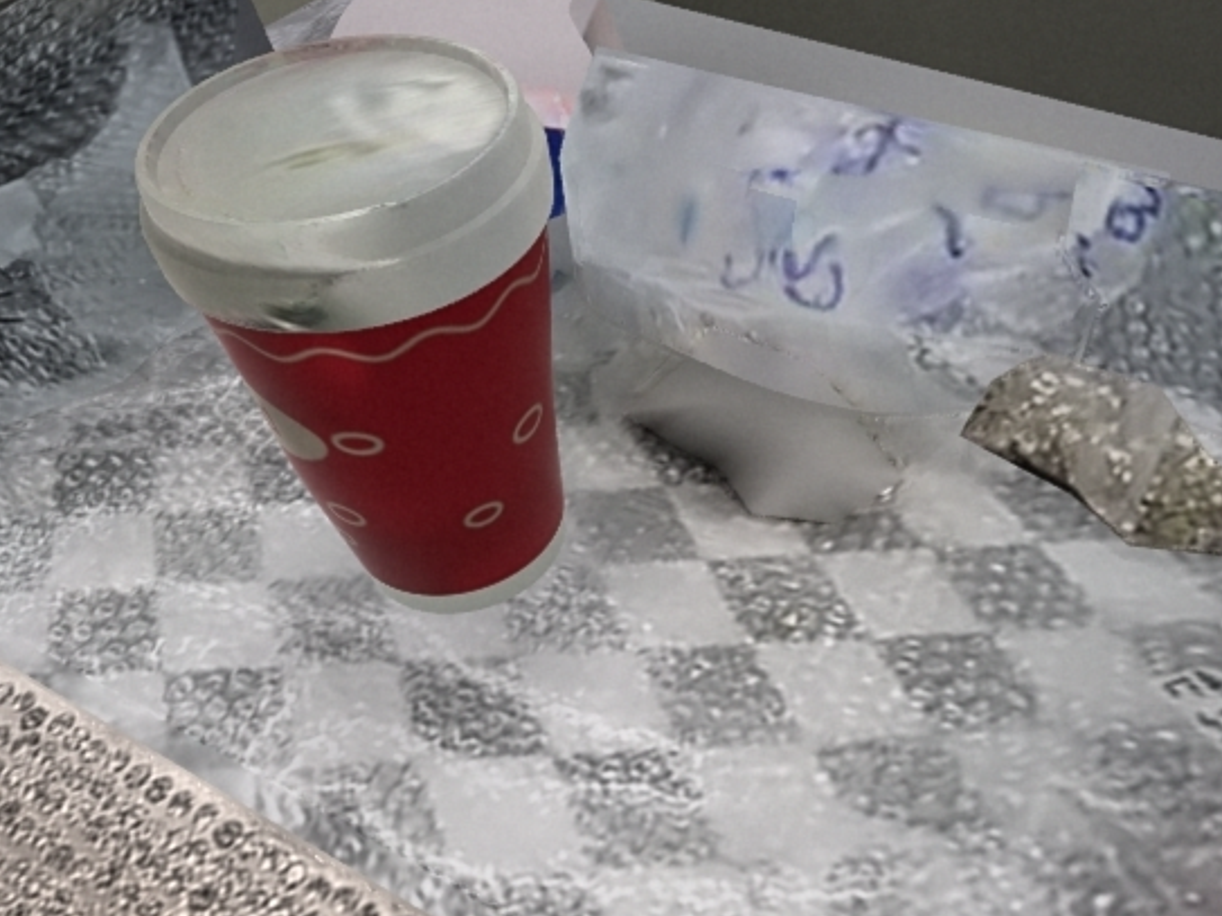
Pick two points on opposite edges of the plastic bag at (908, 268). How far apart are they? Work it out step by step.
Actual span ≈ 18.2 cm
Edges: (565, 192), (1095, 310)
Span in pixels = sqrt((1095 - 565)^2 + (310 - 192)^2) = 543 px
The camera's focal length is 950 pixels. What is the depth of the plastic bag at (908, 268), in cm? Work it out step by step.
Distance from the camera = focal length * actual span / span in pixels = 950 * 18.2 / 543 = 31.8 cm
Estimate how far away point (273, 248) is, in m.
0.171
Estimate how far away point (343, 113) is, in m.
0.200
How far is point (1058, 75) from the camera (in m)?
1.349
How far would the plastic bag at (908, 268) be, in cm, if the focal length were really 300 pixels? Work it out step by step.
Distance from the camera = focal length * actual span / span in pixels = 300 * 18.2 / 543 = 10.1 cm
